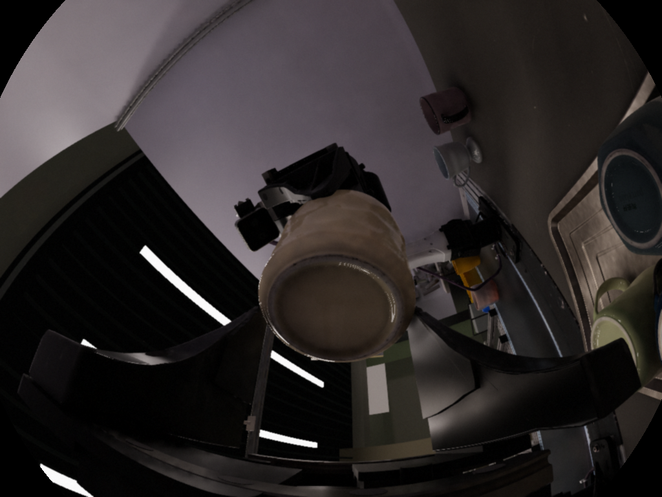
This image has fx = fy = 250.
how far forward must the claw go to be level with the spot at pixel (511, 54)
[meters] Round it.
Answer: 0.24 meters
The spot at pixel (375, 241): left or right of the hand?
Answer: right
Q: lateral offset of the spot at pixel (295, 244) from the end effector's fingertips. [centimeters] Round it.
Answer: left 2 centimeters
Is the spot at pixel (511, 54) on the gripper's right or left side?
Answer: right
